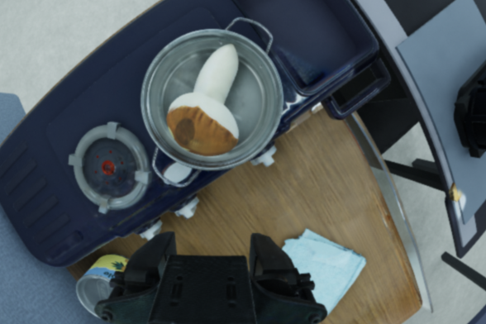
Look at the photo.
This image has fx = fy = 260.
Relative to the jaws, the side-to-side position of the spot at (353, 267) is 17.2 cm right.
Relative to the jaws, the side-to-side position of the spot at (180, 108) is 2.1 cm left.
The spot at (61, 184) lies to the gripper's left.
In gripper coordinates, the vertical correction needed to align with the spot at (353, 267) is 10.9 cm down.
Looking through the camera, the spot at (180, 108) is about 16.7 cm away.
